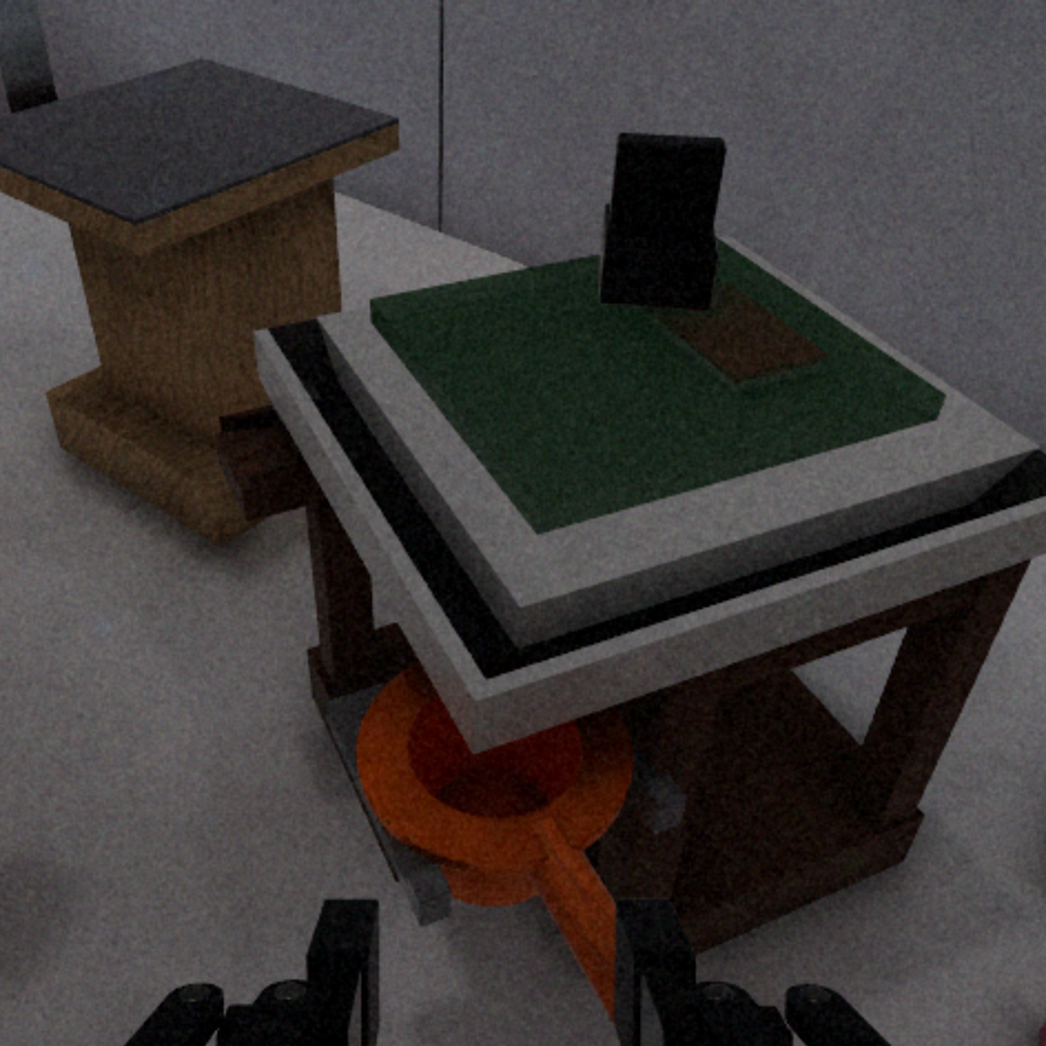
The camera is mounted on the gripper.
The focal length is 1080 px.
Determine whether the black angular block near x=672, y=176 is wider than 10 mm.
yes
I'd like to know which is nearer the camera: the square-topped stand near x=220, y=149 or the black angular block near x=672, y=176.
The black angular block is nearer.
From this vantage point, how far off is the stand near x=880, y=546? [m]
Maybe 0.231 m.
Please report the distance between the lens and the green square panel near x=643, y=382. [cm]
It's 24.7 cm away.
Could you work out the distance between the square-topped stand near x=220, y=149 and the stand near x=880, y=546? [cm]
Approximately 26.1 cm.
